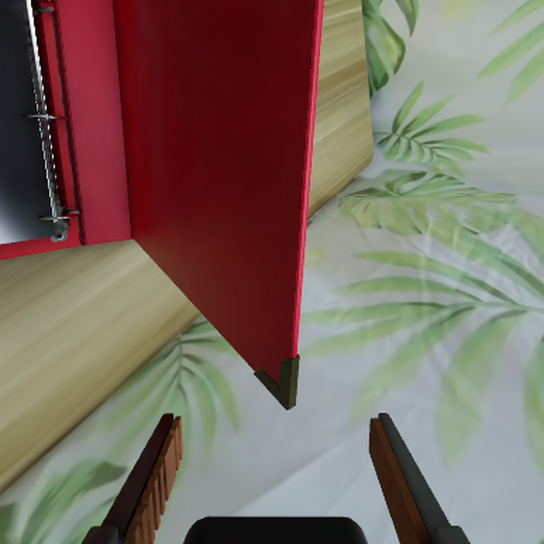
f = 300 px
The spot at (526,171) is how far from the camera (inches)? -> Approx. 18.4 inches
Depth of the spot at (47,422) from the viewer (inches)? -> Approx. 13.7 inches
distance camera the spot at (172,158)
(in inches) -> Approx. 7.4 inches
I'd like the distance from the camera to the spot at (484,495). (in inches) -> Approx. 10.0 inches
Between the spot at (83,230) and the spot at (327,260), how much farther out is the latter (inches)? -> Approx. 6.8 inches
